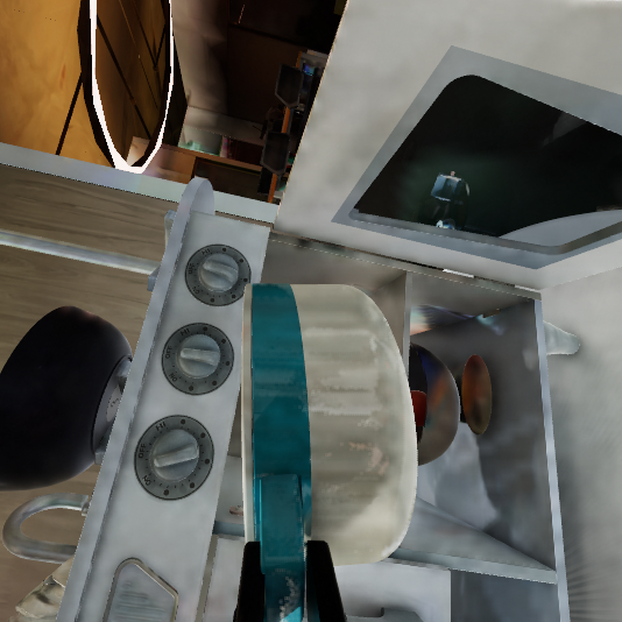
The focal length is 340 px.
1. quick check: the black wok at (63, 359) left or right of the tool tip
Left.
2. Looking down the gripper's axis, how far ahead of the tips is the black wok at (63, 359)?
176 millimetres.
